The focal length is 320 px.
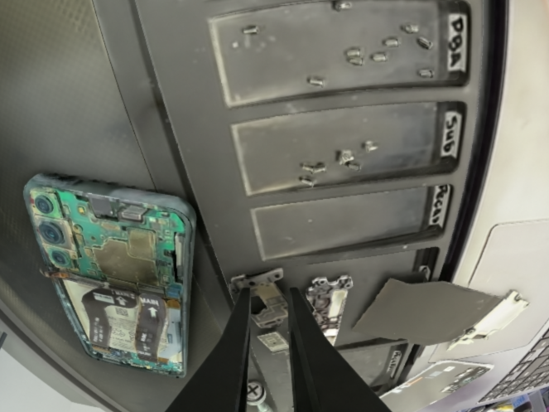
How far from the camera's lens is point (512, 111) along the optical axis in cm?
7.9

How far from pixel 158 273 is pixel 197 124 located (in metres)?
0.07

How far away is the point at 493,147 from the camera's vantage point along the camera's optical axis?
3.43 inches

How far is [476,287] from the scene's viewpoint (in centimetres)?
12.8

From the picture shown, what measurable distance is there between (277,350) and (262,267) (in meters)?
0.06

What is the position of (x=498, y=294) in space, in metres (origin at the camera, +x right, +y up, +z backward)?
(0.114, -0.044, -0.131)

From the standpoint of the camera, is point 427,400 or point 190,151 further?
point 427,400

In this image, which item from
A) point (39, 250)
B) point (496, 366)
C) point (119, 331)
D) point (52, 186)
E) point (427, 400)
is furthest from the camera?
point (427, 400)

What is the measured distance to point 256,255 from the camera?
117mm

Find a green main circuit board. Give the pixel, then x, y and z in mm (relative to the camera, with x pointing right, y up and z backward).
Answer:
[139,264], at (-53, -23, -116)

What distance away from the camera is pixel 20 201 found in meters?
0.11

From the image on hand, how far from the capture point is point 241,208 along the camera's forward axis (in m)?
0.10

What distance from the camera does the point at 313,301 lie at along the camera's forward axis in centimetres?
13.3

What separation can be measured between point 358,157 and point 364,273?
0.182 ft

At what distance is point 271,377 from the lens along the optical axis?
184 millimetres

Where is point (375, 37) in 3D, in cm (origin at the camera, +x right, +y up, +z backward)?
(2.7, 4.5, -7.5)

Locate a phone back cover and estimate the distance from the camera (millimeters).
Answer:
[433, 390], 204 millimeters

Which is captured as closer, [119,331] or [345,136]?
[345,136]

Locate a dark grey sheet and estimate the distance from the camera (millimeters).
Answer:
(419,324), 147 millimeters

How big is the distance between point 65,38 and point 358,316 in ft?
0.54
